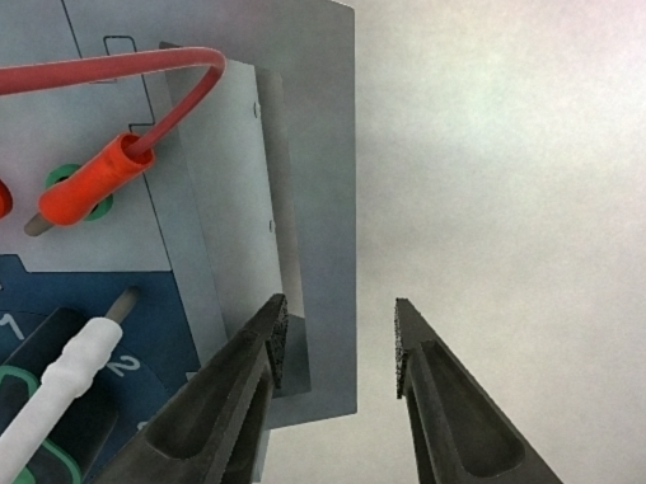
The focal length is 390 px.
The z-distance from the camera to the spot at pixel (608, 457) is 27.1 cm.
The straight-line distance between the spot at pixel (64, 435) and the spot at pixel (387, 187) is 13.8 cm.
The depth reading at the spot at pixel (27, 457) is 7.0 cm.
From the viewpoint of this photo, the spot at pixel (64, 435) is 11.3 cm away.
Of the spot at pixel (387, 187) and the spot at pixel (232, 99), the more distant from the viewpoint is the spot at pixel (387, 187).
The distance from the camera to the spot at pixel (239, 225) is 12.8 cm.
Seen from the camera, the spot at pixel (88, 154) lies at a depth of 8.9 cm.
